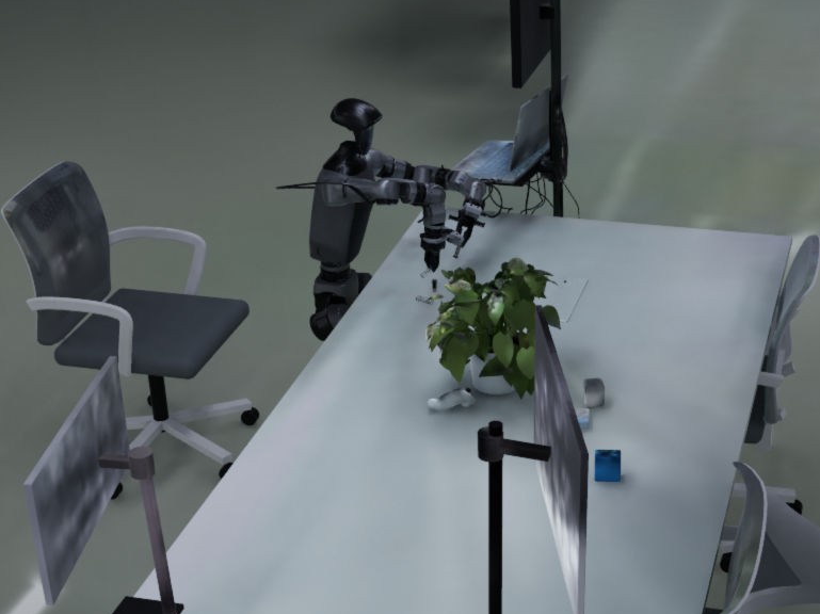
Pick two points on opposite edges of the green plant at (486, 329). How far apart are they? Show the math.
Real size ≈ 33.3 cm
Opposite edges: (473, 385), (502, 263)
Size in the image = sqrt((502 - 473)^2 + (385 - 263)^2) = 125 px
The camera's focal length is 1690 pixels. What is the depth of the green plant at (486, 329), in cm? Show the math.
Distance from the camera = focal length * real size / size in the image = 1690 * 33.3 / 125 = 450.2 cm
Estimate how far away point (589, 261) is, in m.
5.11
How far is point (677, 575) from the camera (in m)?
3.66
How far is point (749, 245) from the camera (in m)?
5.21
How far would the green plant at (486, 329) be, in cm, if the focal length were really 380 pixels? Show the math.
Distance from the camera = focal length * real size / size in the image = 380 * 33.3 / 125 = 101.2 cm
